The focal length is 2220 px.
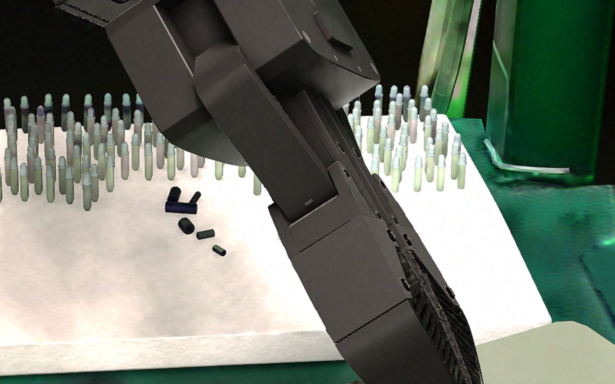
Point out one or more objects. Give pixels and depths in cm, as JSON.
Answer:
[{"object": "pale green cylinder", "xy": [419, 170], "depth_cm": 95.1}]

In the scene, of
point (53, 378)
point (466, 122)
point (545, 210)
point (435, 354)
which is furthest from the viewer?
point (466, 122)

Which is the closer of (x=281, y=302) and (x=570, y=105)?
(x=281, y=302)

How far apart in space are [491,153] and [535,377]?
0.261 metres

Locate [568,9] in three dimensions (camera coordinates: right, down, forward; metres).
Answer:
(0.115, -0.080, 0.979)

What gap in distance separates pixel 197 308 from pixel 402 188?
0.139 meters

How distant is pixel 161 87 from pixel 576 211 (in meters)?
0.340

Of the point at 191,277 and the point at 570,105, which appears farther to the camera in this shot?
the point at 570,105

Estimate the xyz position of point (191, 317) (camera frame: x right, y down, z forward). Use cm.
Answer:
(-4.4, 4.8, 85.0)

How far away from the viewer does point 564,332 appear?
31.77 inches

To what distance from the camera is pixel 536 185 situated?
39.38 inches

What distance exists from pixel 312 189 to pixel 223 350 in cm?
17.9

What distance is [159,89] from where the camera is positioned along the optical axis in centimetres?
68.1

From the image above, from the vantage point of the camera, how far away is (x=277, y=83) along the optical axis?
2.229 ft

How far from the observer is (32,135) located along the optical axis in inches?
38.16

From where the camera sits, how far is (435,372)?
66.3 centimetres

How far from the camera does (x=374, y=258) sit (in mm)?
664

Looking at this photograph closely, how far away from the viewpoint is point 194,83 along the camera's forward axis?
67.3 cm
